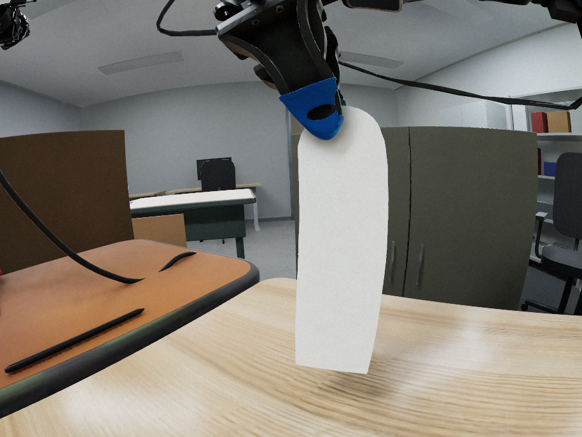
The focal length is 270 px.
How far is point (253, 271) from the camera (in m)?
0.400
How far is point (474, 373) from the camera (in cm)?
14.9
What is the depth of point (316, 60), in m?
0.115
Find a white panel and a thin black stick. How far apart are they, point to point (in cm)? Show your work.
White panel: pixel (326, 174), depth ~ 13.8 cm
Thin black stick: pixel (58, 349), depth ~ 18.6 cm
Gap across the image ~ 26.7 cm
Depth gap = 18.6 - 13.8 = 4.8 cm
Total distance = sqrt(gap across the image**2 + depth gap**2) = sqrt(26.7**2 + 4.8**2) = 27.1 cm
